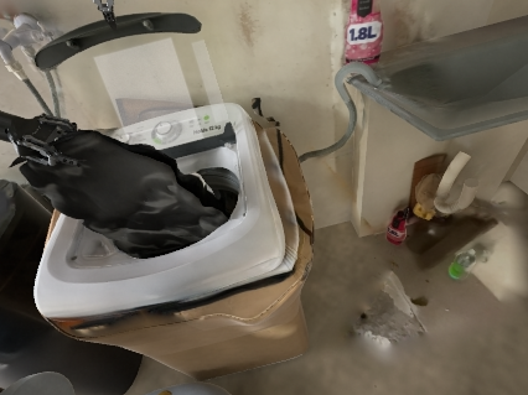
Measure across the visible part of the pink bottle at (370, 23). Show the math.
Actual size: about 10.8 cm
Edge pixels: (348, 20), (384, 25)
Size in pixels = sqrt((384 - 348)^2 + (25 - 20)^2) = 36 px
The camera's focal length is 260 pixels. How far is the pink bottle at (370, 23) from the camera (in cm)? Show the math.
Distance = focal length * actual size / size in pixels = 260 * 10.8 / 36 = 78.0 cm
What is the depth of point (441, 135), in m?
0.590
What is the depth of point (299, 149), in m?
1.224
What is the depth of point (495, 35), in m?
0.908
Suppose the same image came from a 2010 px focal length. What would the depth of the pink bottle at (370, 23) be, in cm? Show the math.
Distance = focal length * actual size / size in pixels = 2010 * 10.8 / 36 = 603.0 cm
